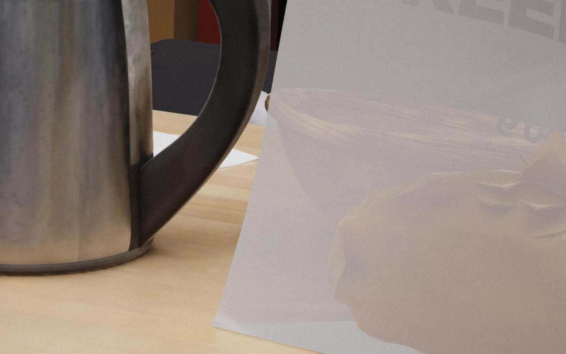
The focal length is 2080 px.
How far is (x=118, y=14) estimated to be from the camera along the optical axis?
1.116m

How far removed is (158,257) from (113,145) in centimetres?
7.5

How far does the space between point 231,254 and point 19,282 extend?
5.14 inches

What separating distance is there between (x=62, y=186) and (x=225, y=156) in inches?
3.75

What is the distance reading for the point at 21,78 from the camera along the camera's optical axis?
3.588ft

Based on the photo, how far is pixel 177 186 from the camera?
1138mm

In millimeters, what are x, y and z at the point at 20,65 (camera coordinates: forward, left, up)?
(1093, 138, 58)

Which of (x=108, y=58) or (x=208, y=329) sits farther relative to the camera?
(x=108, y=58)

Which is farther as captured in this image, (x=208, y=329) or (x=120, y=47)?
(x=120, y=47)

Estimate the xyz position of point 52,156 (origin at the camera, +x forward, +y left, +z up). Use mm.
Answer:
(1104, 122, 11)

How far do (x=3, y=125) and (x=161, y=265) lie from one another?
119 mm

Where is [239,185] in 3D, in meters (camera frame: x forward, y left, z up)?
(1.326, 0.028, -0.005)

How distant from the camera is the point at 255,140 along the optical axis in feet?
4.762

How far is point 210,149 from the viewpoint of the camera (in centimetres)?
112.9

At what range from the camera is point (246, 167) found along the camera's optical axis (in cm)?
137.5

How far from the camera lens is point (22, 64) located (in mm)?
1093

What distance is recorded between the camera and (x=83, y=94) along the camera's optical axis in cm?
110.5

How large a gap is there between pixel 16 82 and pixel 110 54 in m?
0.054

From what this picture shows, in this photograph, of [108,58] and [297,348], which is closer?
[297,348]

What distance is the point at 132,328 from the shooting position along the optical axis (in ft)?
3.389

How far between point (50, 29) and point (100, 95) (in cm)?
4.6
